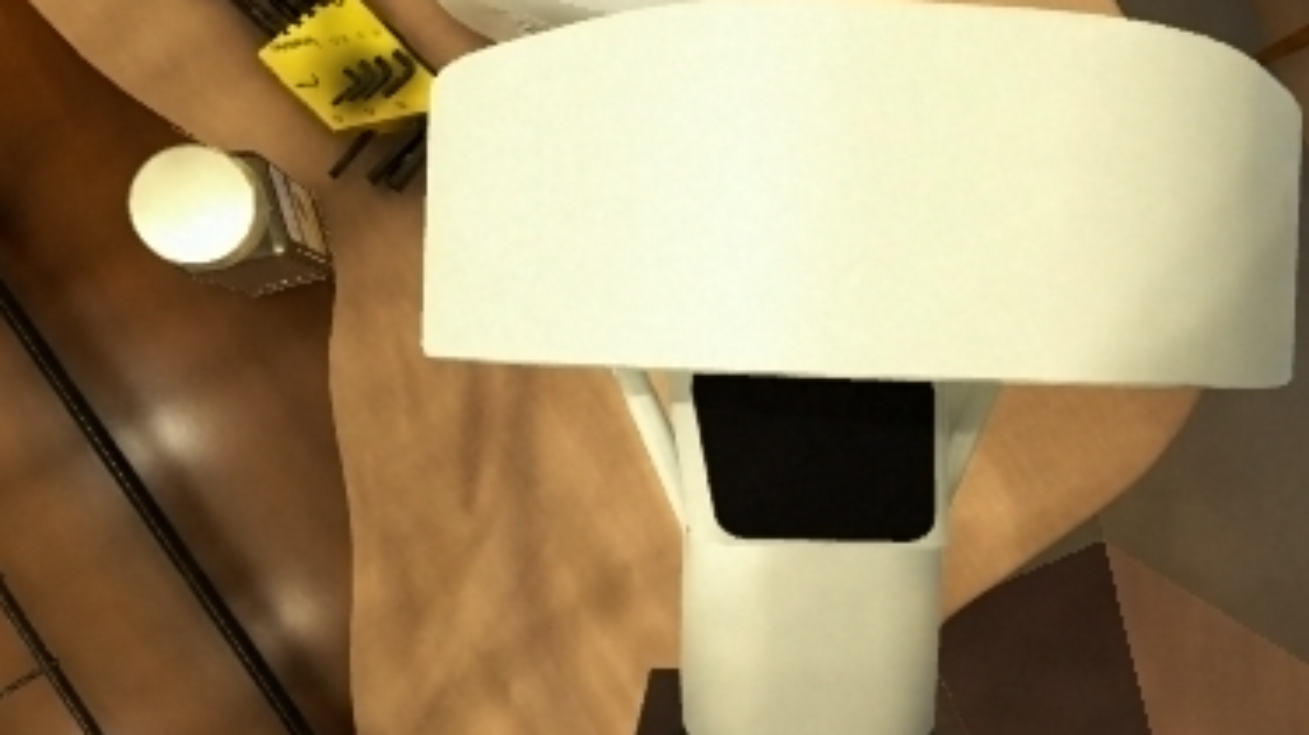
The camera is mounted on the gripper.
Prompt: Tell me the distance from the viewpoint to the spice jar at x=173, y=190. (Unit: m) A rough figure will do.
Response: 0.36

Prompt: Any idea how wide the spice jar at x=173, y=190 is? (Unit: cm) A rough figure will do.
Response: 6

